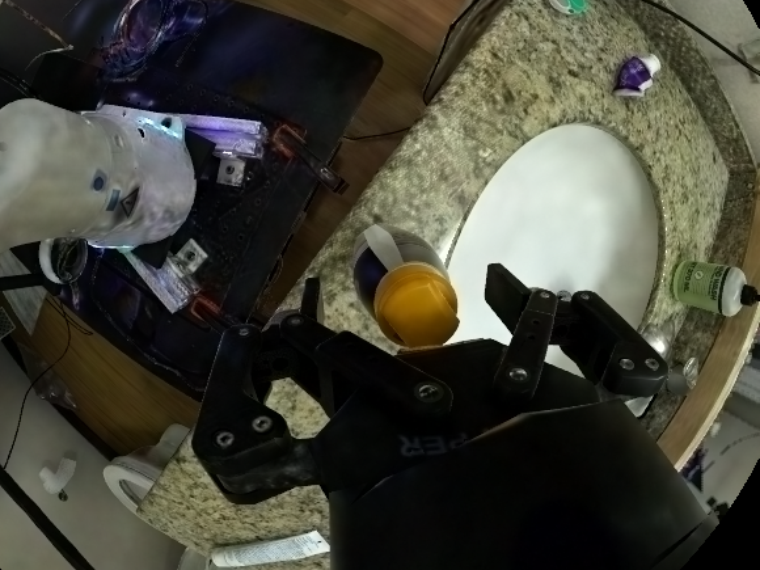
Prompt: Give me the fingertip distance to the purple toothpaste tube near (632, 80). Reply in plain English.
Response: Distance from the claw tips to the purple toothpaste tube near (632, 80) is estimated at 44.2 cm.

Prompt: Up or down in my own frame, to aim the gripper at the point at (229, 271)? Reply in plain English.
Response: In the end effector's frame, pointing straight at the point at (229, 271) requires the gripper to move down.

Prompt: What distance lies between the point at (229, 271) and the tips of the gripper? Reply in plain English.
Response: The separation between the fingertips and the point at (229, 271) measures 30.5 cm.

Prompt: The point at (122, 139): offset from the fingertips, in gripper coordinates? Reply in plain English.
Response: The TCP reaches the point at (122, 139) after a tool-frame translation of 22.9 cm left, 8.4 cm up and 10.0 cm forward.

